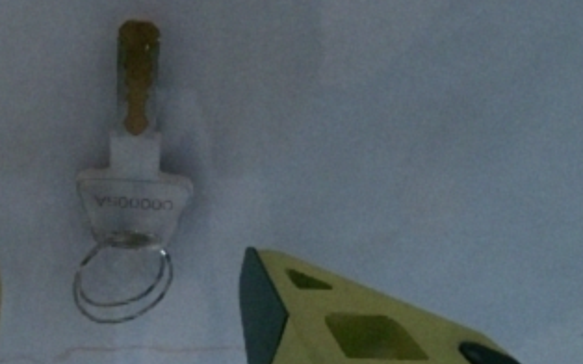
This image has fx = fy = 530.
lens-to-large key located at (149, 205) distance: 10 cm.
nearer of pixel (62, 303) and pixel (249, 88): Pixel (249, 88).
nearest to cam (pixel (320, 333)|pixel (233, 338)): Pixel (320, 333).
the large key located at (149, 205) / pixel (320, 333) distance: 4 cm.
pixel (168, 342) distance from lens: 15 cm.
front-most of pixel (468, 247), pixel (51, 108): Pixel (51, 108).
